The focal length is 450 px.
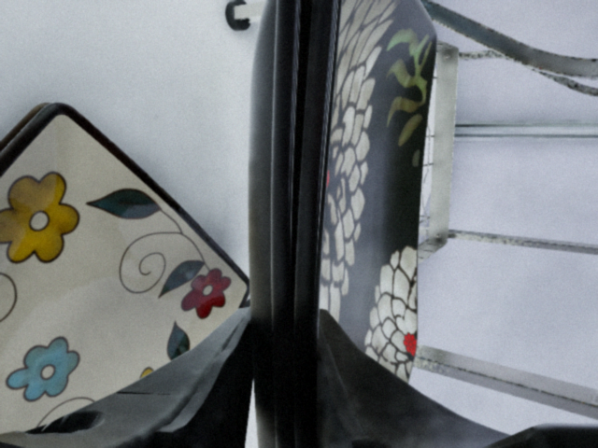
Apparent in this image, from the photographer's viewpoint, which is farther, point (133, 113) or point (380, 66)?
point (133, 113)

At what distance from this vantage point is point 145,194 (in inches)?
11.11

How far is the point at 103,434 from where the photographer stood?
0.157ft

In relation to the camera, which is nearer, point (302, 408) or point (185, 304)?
point (302, 408)

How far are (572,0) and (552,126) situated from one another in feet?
0.785

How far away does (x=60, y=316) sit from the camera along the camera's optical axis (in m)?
0.255

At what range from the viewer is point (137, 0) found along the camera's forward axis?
29.4 cm

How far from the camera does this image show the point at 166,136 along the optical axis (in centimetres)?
32.6

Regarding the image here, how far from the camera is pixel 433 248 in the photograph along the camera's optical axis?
2.134 ft

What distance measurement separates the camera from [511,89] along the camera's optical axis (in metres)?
0.818

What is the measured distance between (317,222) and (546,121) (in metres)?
0.903

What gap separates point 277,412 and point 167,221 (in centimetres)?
22.3

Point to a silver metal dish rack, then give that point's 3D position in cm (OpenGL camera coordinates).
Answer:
[439, 229], at (21.5, -0.8, -68.3)

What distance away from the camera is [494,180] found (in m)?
0.846

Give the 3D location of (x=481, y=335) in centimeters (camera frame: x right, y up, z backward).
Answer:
(27.9, -17.1, -68.1)

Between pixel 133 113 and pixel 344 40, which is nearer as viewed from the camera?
pixel 344 40

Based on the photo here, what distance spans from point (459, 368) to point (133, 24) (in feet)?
1.046

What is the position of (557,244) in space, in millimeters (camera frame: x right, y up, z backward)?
(347, -27, -598)
